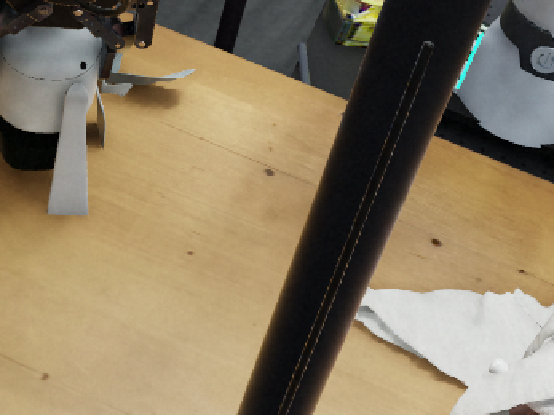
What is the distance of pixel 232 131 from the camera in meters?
0.973

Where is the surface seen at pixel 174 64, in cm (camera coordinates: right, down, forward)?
(-10.2, -14.2, 102.6)

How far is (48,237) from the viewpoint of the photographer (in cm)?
82.2

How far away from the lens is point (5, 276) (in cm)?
78.3

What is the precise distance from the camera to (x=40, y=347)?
0.746 meters

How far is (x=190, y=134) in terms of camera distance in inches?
37.59

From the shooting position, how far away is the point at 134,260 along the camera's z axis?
82.7 centimetres

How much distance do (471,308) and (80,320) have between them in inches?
12.47

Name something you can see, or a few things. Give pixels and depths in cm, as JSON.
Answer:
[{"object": "white cloth", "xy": [550, 363], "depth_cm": 72.4}]

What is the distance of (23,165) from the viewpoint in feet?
2.751

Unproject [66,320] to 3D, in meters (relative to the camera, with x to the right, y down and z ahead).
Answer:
(-0.155, 0.082, 0.769)

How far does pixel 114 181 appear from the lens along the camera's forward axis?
0.886m
